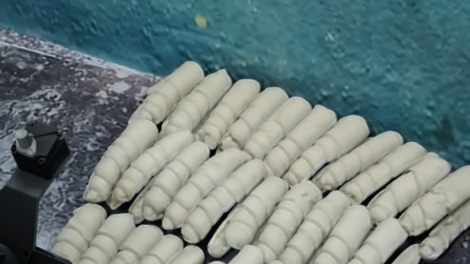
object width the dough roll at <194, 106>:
0.02m
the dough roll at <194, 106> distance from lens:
1.15m
